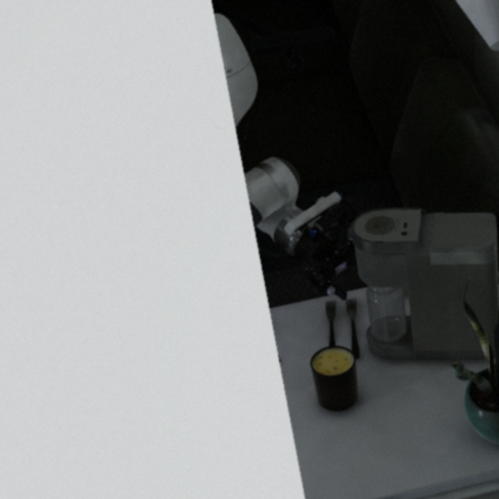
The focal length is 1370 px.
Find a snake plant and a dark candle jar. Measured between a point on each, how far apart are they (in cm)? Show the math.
Snake plant: pixel (494, 407), depth ~ 255.3 cm
Dark candle jar: pixel (325, 369), depth ~ 266.5 cm
Difference in the image plane ~ 32.7 cm
Depth difference = 266.5 - 255.3 = 11.2 cm
Straight-line distance = sqrt(difference in the image plane**2 + depth difference**2) = sqrt(32.7**2 + 11.2**2) = 34.6 cm
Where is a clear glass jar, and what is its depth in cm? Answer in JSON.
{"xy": [392, 314], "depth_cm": 275.1}
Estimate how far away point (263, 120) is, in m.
3.94
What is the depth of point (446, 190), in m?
3.23
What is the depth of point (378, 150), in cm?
379.4
